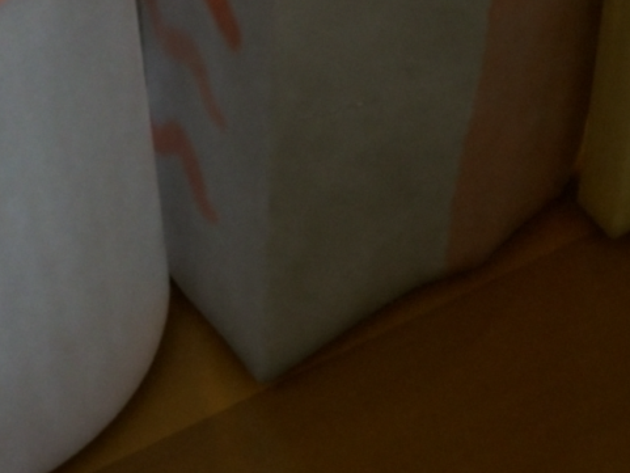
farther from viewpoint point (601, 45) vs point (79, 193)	point (601, 45)
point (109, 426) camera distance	17.0 in
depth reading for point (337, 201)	16.0 in
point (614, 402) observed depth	16.6 in
